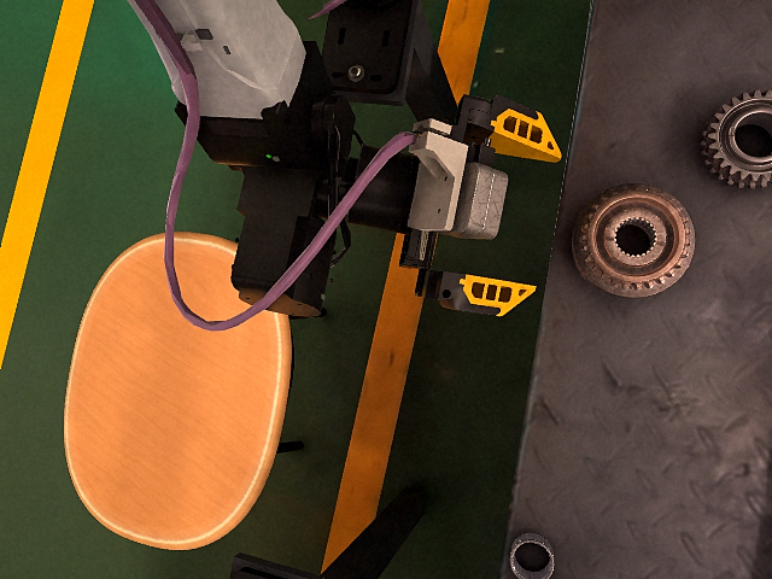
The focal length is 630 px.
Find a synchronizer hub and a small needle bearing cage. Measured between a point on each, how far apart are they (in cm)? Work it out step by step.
Synchronizer hub: at (674, 226), depth ≈ 44.2 cm
Small needle bearing cage: at (541, 574), depth ≈ 47.8 cm
Difference across the image ≈ 27.3 cm
Depth difference = 47.8 - 44.2 = 3.6 cm
Straight-line distance = sqrt(difference across the image^2 + depth difference^2) = sqrt(27.3^2 + 3.6^2) = 27.5 cm
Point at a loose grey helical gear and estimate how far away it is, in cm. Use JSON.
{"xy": [721, 132], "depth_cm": 46.1}
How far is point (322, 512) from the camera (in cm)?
123.9
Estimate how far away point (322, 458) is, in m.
1.249
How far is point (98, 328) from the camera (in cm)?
91.5
